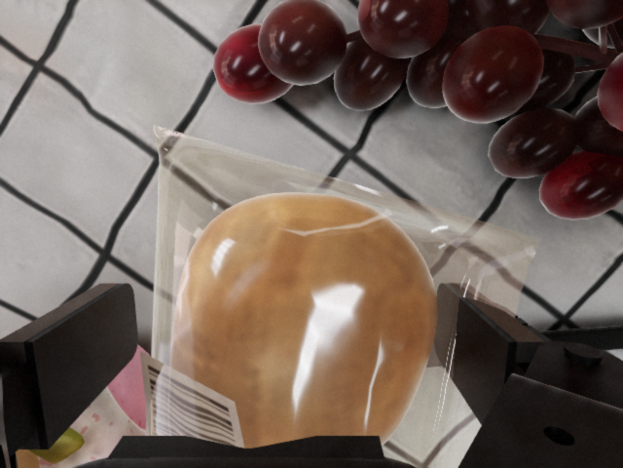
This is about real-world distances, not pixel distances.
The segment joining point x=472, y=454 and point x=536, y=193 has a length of 11.3 centimetres.
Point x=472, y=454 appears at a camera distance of 3.2 centimetres.
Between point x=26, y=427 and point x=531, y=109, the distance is 14.0 centimetres.
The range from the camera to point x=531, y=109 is 10.5 centimetres.
